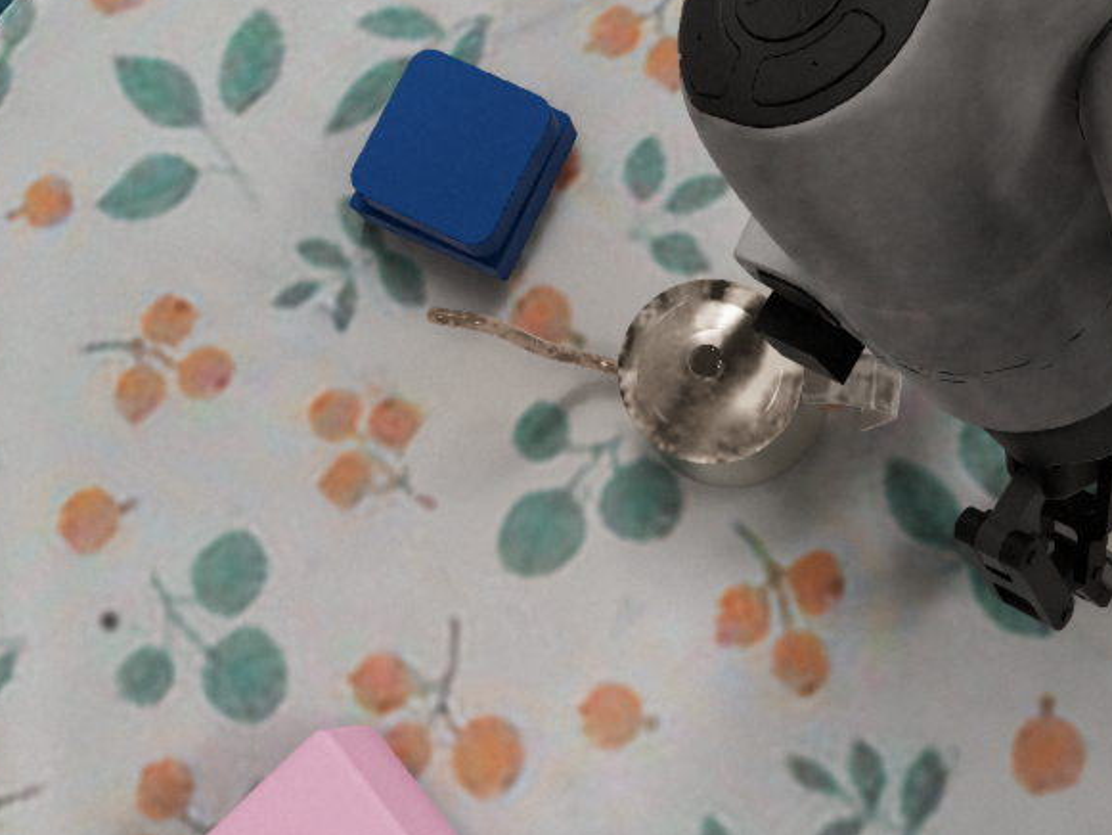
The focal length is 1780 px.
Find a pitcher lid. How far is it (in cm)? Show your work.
Pixel: (733, 406)
Opposite edges: (663, 291), (750, 455)
Apparent size = sqrt((750 - 663)^2 + (455 - 291)^2) = 186 px
Actual size: about 6.5 cm
Depth = focal length * actual size / apparent size = 1780 * 6.5 / 186 = 62.2 cm
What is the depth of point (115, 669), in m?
0.70
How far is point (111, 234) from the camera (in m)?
0.75
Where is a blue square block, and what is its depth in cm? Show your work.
Pixel: (469, 169)
Opposite edges: (377, 122), (545, 202)
Apparent size = sqrt((545 - 377)^2 + (202 - 122)^2) = 186 px
Actual size: about 7.6 cm
Depth = focal length * actual size / apparent size = 1780 * 7.6 / 186 = 72.7 cm
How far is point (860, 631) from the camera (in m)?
0.66
